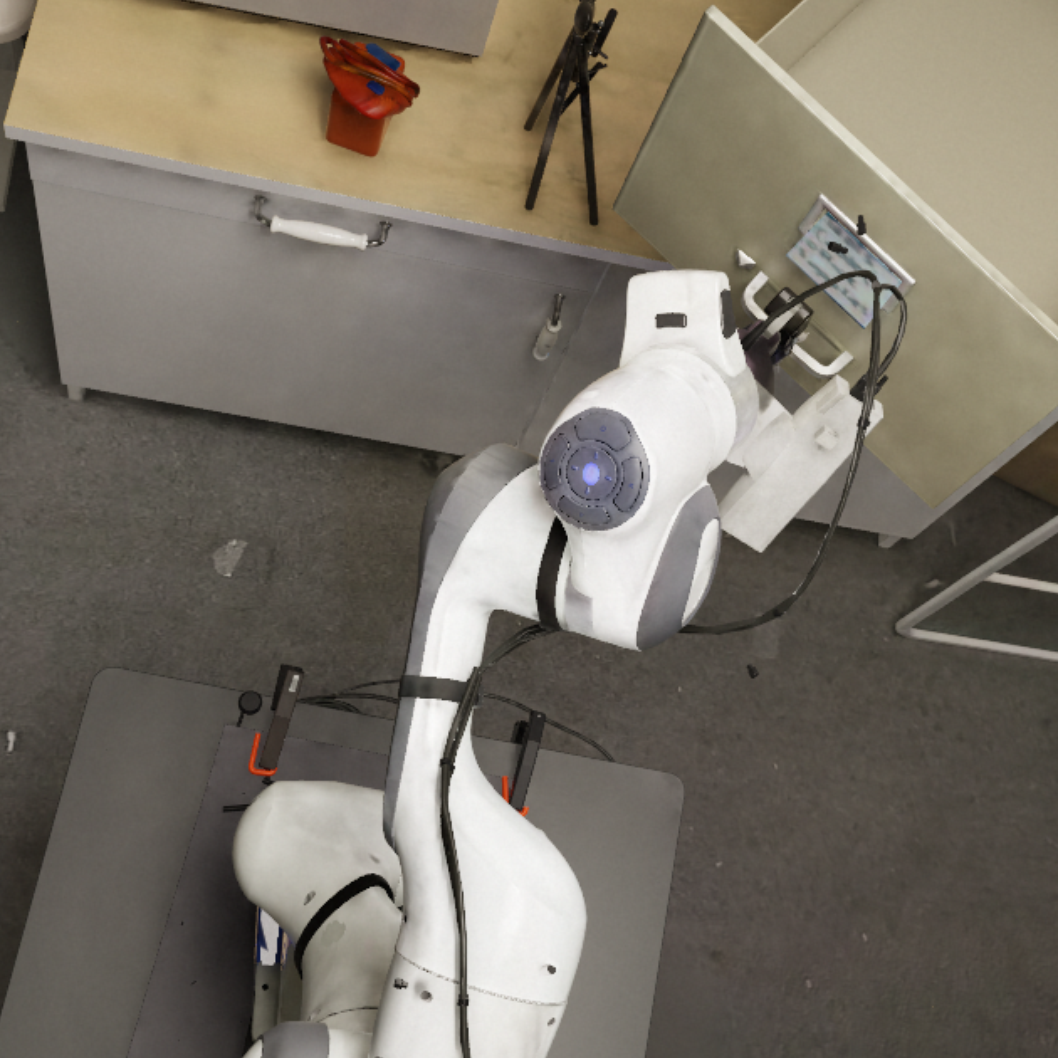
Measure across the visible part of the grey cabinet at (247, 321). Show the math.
Actual size: about 60.3 cm
Opposite edges: (47, 281), (547, 381)
Apparent size = sqrt((547 - 47)^2 + (381 - 281)^2) = 510 px
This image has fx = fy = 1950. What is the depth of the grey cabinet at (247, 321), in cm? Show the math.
Depth = focal length * actual size / apparent size = 1950 * 60.3 / 510 = 230.6 cm
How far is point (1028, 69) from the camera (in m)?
1.705
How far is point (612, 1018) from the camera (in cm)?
193.2
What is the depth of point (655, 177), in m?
1.472
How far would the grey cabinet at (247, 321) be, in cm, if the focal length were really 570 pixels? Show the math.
Depth = focal length * actual size / apparent size = 570 * 60.3 / 510 = 67.4 cm
